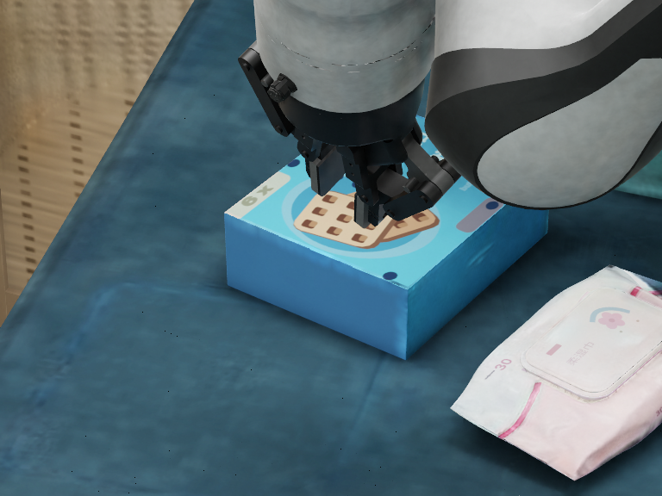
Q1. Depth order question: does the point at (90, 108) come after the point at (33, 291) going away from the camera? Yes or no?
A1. yes

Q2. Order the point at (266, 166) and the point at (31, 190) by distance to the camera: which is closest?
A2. the point at (266, 166)

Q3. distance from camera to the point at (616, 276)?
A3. 141 centimetres

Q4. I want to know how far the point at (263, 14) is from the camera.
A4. 107 centimetres

